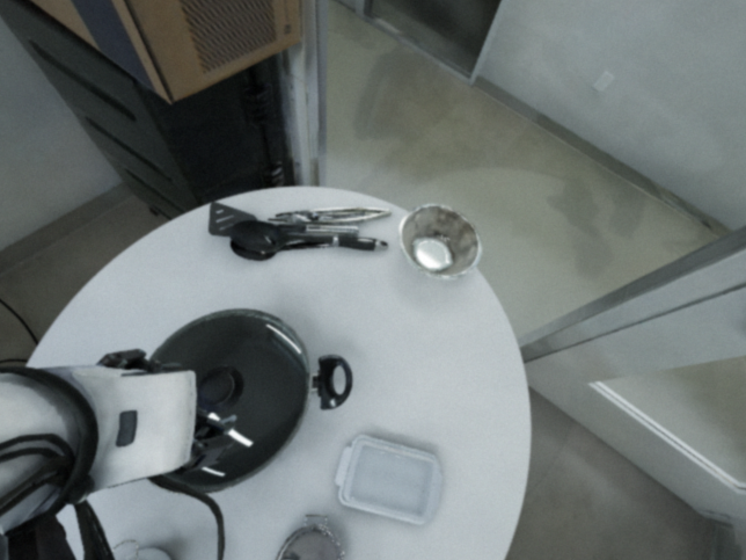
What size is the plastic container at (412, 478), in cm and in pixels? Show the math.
Actual size ≈ 15.0 cm
Edge pixels: (348, 469), (438, 492)
Size in the image = sqrt((438 - 348)^2 + (492 - 469)^2) = 93 px
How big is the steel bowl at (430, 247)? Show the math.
Actual size ≈ 19.8 cm
Edge pixels: (398, 241), (481, 241)
Size in the image = 481 - 398 = 83 px
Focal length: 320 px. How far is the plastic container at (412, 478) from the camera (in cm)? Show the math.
Distance from the camera = focal length * actual size / size in the image = 320 * 15.0 / 93 = 51.6 cm
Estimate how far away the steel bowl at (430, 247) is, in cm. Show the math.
Distance from the camera = focal length * actual size / size in the image = 320 * 19.8 / 83 = 76.3 cm
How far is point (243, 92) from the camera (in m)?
0.840
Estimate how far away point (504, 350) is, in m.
0.726
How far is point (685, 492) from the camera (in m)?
1.279
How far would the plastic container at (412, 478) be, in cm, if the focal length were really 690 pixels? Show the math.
Distance from the camera = focal length * actual size / size in the image = 690 * 15.0 / 93 = 111.3 cm
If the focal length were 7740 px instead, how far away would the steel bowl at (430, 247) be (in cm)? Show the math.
Distance from the camera = focal length * actual size / size in the image = 7740 * 19.8 / 83 = 1846.4 cm
